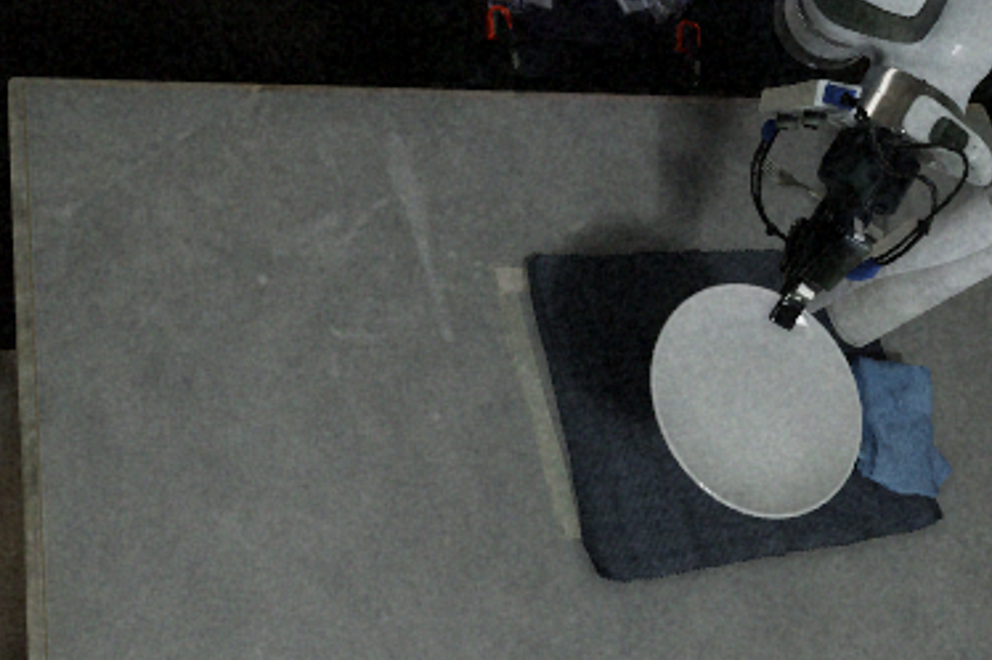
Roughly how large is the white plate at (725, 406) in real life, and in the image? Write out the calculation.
True span ≈ 19.5 cm
Edges: (671, 315), (840, 485)
Span in pixels = sqrt((840 - 671)^2 + (485 - 315)^2) = 240 px
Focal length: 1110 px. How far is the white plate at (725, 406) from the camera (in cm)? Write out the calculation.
Distance from the camera = focal length * true span / span in pixels = 1110 * 19.5 / 240 = 90.2 cm
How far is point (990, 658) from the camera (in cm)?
114.5
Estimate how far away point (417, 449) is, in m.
1.010
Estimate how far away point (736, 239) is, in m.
1.254
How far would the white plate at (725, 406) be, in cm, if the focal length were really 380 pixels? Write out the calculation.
Distance from the camera = focal length * true span / span in pixels = 380 * 19.5 / 240 = 30.9 cm
